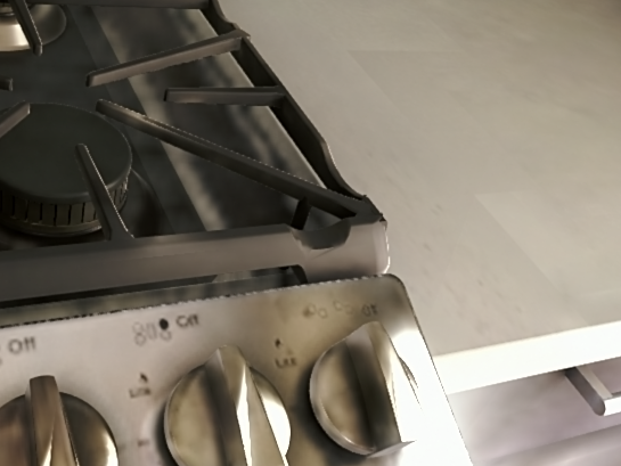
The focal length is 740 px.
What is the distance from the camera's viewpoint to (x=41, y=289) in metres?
0.29

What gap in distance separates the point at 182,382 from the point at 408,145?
0.31 metres

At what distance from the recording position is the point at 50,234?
1.317ft

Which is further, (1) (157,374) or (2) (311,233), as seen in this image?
(2) (311,233)

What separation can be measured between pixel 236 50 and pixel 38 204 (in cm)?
18.8

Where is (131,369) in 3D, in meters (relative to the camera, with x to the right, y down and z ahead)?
(-0.073, 0.056, 0.293)

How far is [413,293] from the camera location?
425mm

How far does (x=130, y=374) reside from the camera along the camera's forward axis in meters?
0.29

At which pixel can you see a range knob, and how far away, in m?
[222,433], 0.278 m

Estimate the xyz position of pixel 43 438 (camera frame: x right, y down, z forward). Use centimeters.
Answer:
(-8.8, 6.8, 23.3)

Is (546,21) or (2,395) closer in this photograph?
(2,395)

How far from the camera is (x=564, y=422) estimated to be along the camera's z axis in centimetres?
62.4

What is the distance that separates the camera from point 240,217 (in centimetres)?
46.2

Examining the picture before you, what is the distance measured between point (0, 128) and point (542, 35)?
0.59 metres

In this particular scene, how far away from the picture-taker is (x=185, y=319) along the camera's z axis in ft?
1.03

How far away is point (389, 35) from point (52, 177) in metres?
0.39

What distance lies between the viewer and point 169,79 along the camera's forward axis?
1.819 ft

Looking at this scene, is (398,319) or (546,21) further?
(546,21)
